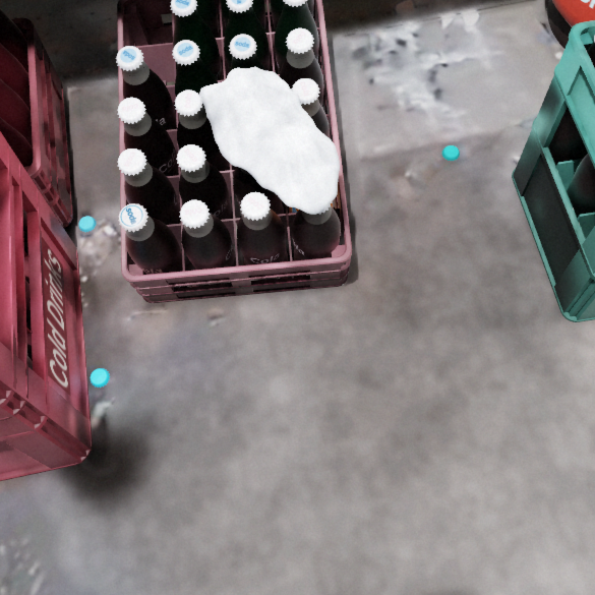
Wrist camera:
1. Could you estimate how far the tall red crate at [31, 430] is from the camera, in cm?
66.4
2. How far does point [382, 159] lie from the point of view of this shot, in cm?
96.1
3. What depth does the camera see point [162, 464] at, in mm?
797
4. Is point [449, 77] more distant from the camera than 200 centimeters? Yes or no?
No.
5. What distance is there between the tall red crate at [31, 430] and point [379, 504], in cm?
37.2
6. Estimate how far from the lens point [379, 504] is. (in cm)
77.2
